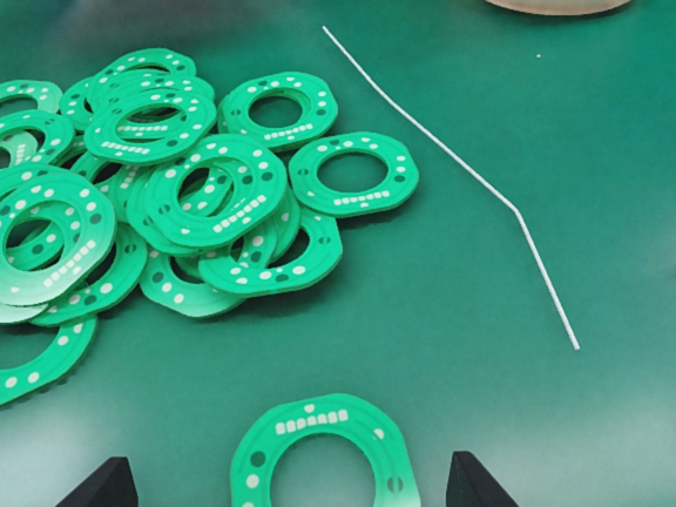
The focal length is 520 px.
Work out whether the surface at (286, 142) or the green ring circuit board @ (338, 412) is the more distant one.
surface at (286, 142)

Which of these two is further from the camera: the surface at (470, 462), the surface at (48, 207)?
surface at (48, 207)

Estimate how far from the lens the surface at (416, 249) is. Answer in centimetres. Leave out the unit.
15.3

The green ring circuit board @ (338, 412) and the surface at (518, 132): distance in centimetres? Leave out the unit.
11.6

For my depth test, please say which of the surface at (518, 132) and the surface at (320, 320) is the farther object.
surface at (518, 132)

